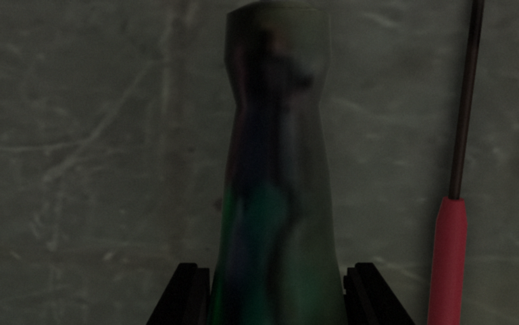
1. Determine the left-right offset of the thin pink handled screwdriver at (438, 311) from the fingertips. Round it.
right 5 cm
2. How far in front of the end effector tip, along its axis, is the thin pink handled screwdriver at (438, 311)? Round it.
about 3 cm
